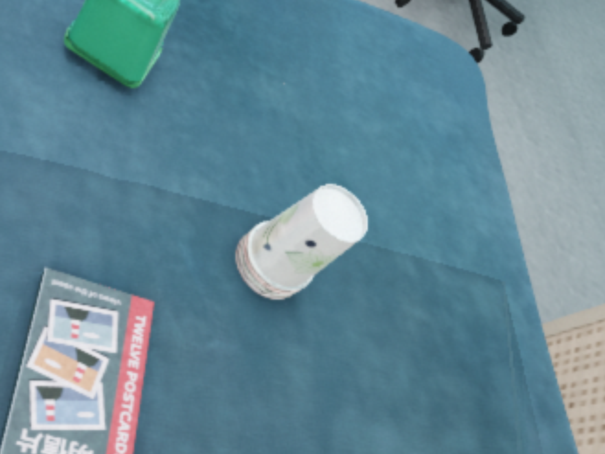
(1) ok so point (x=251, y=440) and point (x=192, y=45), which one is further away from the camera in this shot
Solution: point (x=192, y=45)
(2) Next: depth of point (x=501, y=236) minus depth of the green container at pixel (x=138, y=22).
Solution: about 28.6 centimetres
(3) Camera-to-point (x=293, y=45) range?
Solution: about 75.4 centimetres
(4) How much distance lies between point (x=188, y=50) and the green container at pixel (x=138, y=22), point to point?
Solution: about 12.3 centimetres
